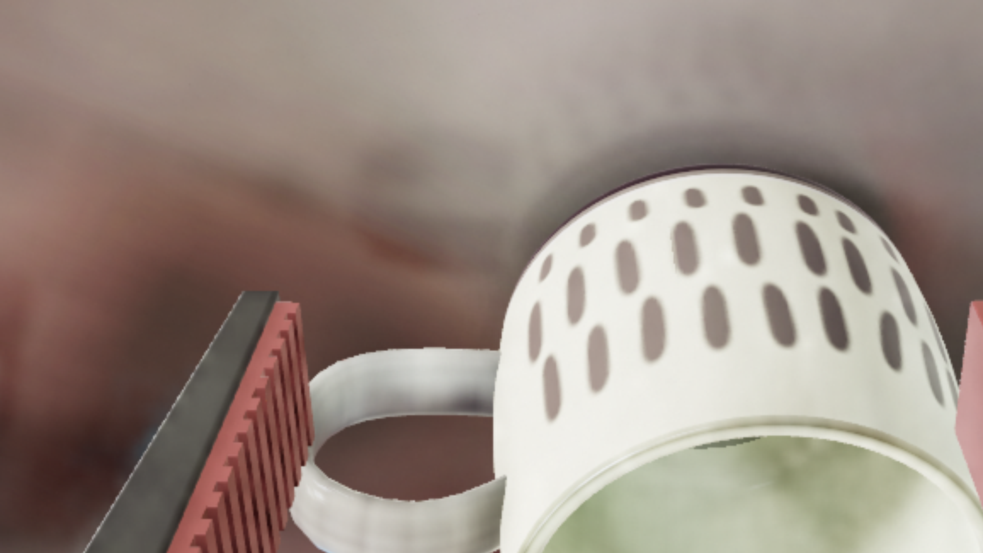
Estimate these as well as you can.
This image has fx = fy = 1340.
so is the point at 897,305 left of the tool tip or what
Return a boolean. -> false
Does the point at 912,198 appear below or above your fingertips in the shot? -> above
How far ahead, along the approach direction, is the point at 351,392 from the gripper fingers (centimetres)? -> about 8.0 centimetres
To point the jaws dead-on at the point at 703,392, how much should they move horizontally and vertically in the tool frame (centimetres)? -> right by 1.3 centimetres, down by 3.9 centimetres
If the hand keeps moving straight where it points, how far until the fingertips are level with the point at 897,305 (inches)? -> about 2.8 inches
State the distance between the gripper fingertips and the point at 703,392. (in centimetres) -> about 5.4 centimetres
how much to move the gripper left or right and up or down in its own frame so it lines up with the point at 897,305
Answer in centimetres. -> right by 5.5 centimetres, down by 4.4 centimetres
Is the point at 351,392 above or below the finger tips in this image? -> below
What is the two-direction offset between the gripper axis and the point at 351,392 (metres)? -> left by 0.061 metres, down by 0.071 metres
